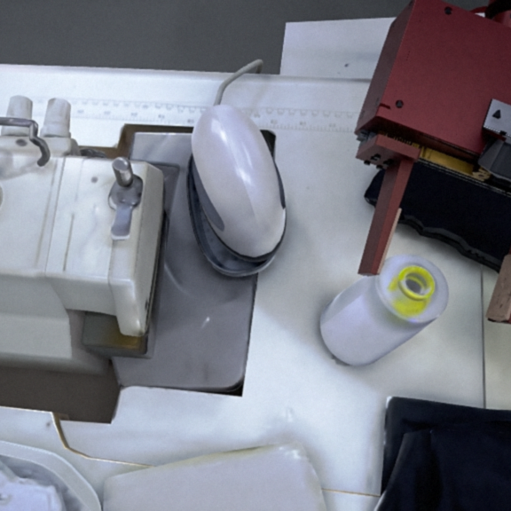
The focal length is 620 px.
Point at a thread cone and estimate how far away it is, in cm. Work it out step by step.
Pixel: (392, 298)
Edge pixels: (361, 278), (407, 340)
Size in pixels = √((407 − 361)² + (340 − 278)²) = 77 px
Actual size ≈ 5.1 cm
Distance from the camera = focal length × actual size ÷ size in pixels = 620 × 5.1 ÷ 77 = 41.1 cm
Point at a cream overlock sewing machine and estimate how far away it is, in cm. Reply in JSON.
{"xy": [79, 260], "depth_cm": 40.4}
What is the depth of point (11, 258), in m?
0.409
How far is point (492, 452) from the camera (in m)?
0.400
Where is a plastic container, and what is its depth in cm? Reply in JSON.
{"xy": [76, 482], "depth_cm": 42.2}
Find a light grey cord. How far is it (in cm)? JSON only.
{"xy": [218, 96], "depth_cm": 49.7}
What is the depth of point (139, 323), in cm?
43.0
